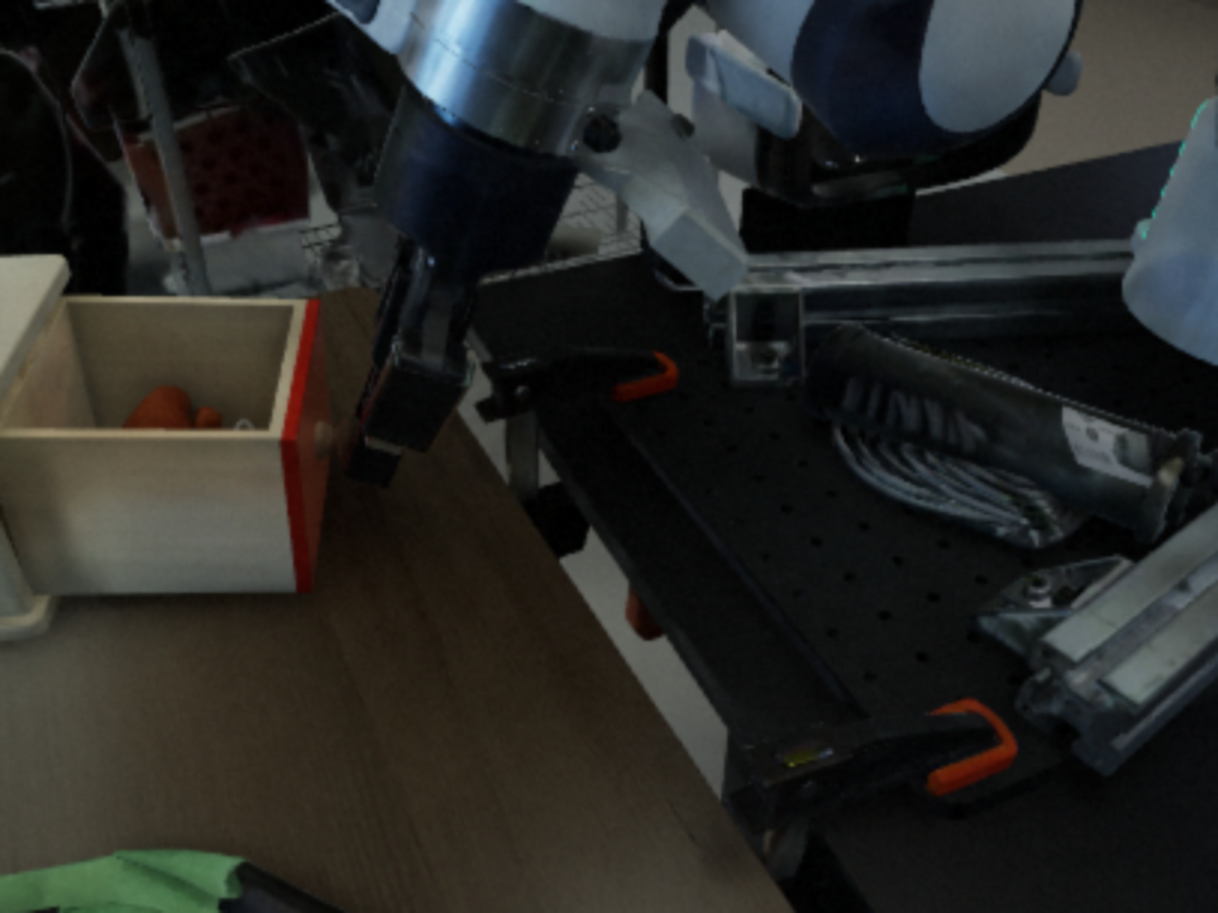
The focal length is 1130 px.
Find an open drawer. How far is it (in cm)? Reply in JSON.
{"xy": [237, 534], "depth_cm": 48.4}
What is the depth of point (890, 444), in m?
0.54
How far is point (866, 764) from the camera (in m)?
0.38
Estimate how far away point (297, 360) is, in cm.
50.1
